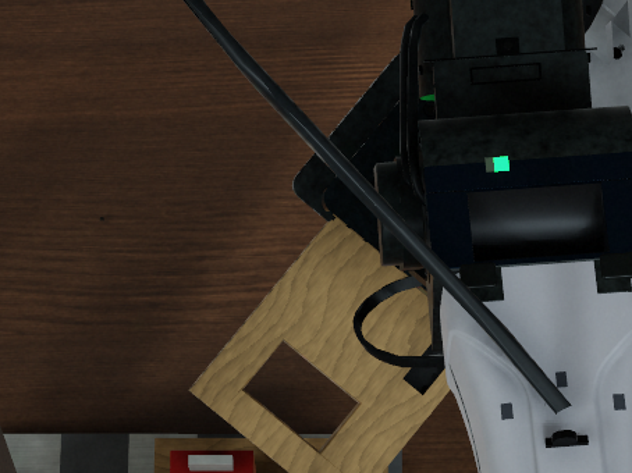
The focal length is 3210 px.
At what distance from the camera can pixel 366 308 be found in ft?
3.72

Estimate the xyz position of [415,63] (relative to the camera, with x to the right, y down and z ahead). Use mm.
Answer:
(32, -55, 1023)

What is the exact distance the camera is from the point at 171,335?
4.728 feet

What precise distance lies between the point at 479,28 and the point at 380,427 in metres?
0.25

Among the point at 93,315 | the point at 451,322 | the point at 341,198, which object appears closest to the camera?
the point at 451,322

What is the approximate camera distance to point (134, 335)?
144.1 cm

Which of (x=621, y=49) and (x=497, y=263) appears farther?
(x=621, y=49)

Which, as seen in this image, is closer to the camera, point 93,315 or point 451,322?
point 451,322

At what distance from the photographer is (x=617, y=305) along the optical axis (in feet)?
3.14

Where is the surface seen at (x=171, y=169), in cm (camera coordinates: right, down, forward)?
(-6.6, -3.1, 147.2)

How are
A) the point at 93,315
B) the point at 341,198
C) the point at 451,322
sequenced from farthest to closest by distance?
the point at 93,315 → the point at 341,198 → the point at 451,322

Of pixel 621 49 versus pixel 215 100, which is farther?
pixel 215 100

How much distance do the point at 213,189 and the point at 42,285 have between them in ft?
0.29

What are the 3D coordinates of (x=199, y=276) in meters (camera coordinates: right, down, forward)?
(-0.053, 0.018, 1.452)

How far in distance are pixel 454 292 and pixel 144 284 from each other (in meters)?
0.53

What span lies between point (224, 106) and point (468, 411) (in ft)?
1.75

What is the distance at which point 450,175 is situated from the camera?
97.8 centimetres

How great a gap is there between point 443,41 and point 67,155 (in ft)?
1.46

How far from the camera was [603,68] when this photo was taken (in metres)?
1.17

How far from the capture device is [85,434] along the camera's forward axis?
1.41 m

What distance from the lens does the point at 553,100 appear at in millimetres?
1037

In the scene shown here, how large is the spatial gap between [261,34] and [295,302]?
0.925 ft

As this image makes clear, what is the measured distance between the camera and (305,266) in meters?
1.24
